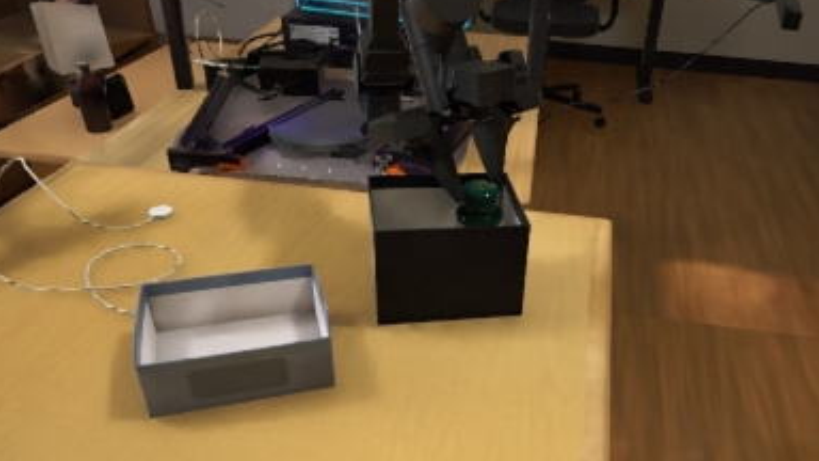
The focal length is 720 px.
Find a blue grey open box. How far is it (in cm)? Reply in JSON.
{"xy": [190, 316], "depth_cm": 70.3}
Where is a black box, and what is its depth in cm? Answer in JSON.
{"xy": [466, 282], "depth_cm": 72.1}
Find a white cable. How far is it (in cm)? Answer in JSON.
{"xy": [154, 214], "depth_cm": 88.3}
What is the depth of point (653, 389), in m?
1.86
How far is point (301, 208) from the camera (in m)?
0.93
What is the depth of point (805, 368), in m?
1.97
